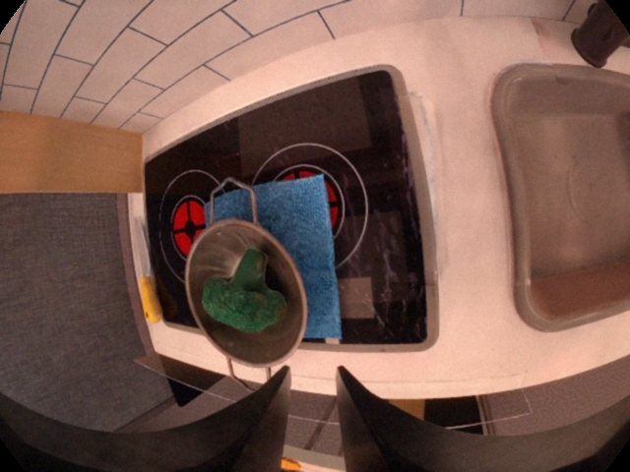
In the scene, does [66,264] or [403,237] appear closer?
[403,237]

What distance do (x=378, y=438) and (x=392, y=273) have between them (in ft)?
0.393

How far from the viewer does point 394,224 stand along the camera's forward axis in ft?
0.494

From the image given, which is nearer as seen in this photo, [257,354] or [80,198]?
[257,354]

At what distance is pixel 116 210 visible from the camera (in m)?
0.315

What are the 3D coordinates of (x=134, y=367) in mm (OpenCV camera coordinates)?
(-285, 207, 299)

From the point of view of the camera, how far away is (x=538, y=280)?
0.538ft

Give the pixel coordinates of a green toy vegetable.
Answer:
(231, 300)

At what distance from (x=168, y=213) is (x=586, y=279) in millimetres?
395

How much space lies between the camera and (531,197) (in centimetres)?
16.6

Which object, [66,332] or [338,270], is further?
[66,332]

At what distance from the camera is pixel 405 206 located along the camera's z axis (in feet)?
0.483

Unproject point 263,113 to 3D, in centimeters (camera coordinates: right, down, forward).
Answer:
(-3.9, -9.3, 17.8)

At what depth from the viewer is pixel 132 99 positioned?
0.175m

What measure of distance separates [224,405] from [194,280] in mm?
1389

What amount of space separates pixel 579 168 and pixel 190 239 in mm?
370

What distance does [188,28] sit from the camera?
11.6cm

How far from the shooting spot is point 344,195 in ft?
0.528

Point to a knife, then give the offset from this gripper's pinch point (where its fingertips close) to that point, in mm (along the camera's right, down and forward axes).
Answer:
[152,302], offset (-174, 9, 126)
